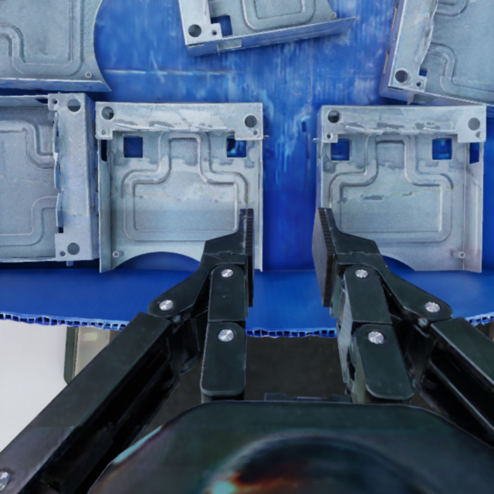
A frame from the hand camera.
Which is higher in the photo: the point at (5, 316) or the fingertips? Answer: In the photo, the fingertips appear higher than the point at (5, 316).
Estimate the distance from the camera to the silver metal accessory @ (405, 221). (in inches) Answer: About 11 inches from the camera.
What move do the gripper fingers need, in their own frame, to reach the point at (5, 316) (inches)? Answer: Roughly 6 inches to the left, 2 inches down and 0 inches forward.
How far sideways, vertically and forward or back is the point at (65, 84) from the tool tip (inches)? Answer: Head 6 inches to the left, 1 inch up and 5 inches forward.
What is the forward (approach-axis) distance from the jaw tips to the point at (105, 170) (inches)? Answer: 4 inches.
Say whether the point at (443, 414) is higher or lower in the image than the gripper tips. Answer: In the image, the point at (443, 414) appears lower than the gripper tips.
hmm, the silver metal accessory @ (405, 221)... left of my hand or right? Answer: My answer: right.
